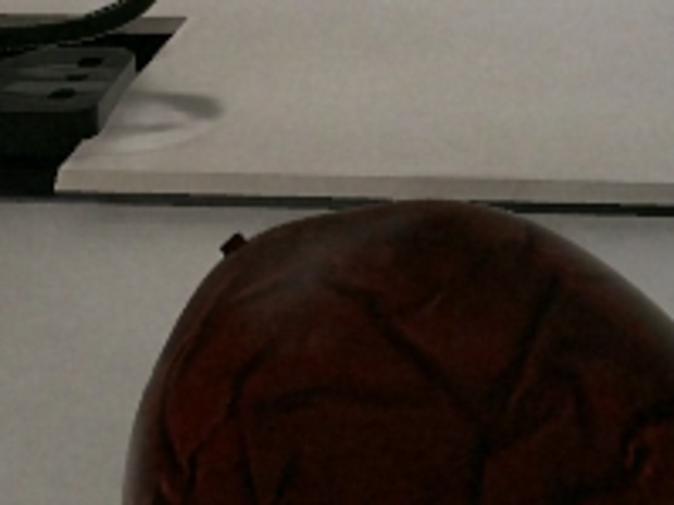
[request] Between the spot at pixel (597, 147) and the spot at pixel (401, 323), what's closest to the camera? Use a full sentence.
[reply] Between the spot at pixel (597, 147) and the spot at pixel (401, 323), the one closer to the camera is the spot at pixel (401, 323).
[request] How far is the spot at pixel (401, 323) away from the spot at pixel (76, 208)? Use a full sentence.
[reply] From the spot at pixel (401, 323) to the spot at pixel (76, 208) it is 22.7 cm.
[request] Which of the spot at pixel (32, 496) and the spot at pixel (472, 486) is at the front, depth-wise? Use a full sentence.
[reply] Of the two, the spot at pixel (32, 496) and the spot at pixel (472, 486), the one nearest the camera is the spot at pixel (472, 486).
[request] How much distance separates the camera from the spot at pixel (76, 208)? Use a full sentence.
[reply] From the lens, the spot at pixel (76, 208) is about 42.1 cm away.
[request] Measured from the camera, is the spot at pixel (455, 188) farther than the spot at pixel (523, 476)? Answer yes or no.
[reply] yes
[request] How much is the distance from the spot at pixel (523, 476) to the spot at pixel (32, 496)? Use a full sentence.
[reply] The spot at pixel (32, 496) lies at a distance from the spot at pixel (523, 476) of about 12.6 cm.
